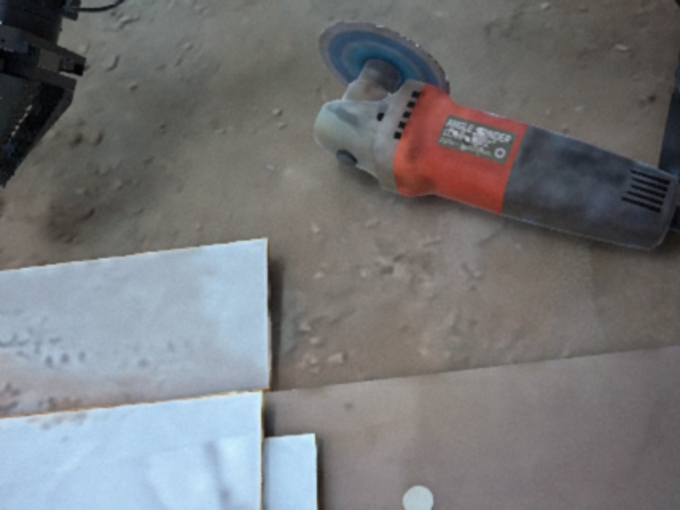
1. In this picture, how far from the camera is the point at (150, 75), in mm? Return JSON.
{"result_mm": 688}
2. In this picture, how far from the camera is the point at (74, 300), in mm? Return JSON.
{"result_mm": 525}
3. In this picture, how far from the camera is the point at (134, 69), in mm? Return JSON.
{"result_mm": 696}
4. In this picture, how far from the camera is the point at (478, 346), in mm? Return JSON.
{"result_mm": 494}
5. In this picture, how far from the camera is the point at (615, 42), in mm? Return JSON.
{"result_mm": 654}
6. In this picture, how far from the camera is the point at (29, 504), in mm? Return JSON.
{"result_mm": 437}
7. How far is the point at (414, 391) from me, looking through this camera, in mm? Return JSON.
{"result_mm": 470}
